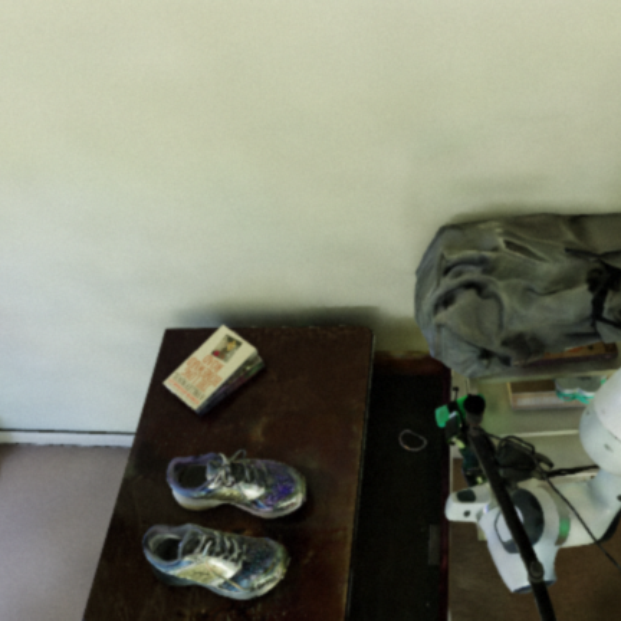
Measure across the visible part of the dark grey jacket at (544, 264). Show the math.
True size: about 25.6 cm
Opposite edges: (538, 213), (556, 353)
Size in the image = sqrt((556 - 538)^2 + (353 - 213)^2) = 141 px
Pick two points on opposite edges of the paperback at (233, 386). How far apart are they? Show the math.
True size: about 14.5 cm
Opposite edges: (211, 408), (261, 359)
Size in the image = sqrt((261 - 211)^2 + (408 - 359)^2) = 70 px
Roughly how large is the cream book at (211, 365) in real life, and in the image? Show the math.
True size: about 17.9 cm
Opposite edges: (180, 397), (240, 338)
Size in the image = sqrt((240 - 180)^2 + (397 - 338)^2) = 84 px
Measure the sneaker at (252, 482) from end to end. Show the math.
True size: about 25.8 cm
Opposite edges: (167, 474), (305, 488)
Size in the image = sqrt((305 - 167)^2 + (488 - 474)^2) = 139 px
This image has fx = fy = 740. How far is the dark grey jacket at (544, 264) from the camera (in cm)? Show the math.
Distance from the camera = focal length * true size / size in the image = 740 * 25.6 / 141 = 134.4 cm
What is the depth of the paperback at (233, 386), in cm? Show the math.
Distance from the camera = focal length * true size / size in the image = 740 * 14.5 / 70 = 153.3 cm
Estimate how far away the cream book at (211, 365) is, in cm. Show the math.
Distance from the camera = focal length * true size / size in the image = 740 * 17.9 / 84 = 157.7 cm
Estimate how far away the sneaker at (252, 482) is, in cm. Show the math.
Distance from the camera = focal length * true size / size in the image = 740 * 25.8 / 139 = 137.4 cm
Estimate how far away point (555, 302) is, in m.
1.218
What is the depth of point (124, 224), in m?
1.511
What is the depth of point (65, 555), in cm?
227.2
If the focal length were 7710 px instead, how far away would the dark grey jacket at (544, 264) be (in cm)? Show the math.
Distance from the camera = focal length * true size / size in the image = 7710 * 25.6 / 141 = 1399.8 cm
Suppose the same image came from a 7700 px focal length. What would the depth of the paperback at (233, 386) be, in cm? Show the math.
Distance from the camera = focal length * true size / size in the image = 7700 * 14.5 / 70 = 1595.0 cm
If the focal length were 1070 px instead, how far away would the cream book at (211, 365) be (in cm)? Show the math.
Distance from the camera = focal length * true size / size in the image = 1070 * 17.9 / 84 = 228.0 cm
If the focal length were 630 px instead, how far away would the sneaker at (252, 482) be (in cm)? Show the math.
Distance from the camera = focal length * true size / size in the image = 630 * 25.8 / 139 = 116.9 cm
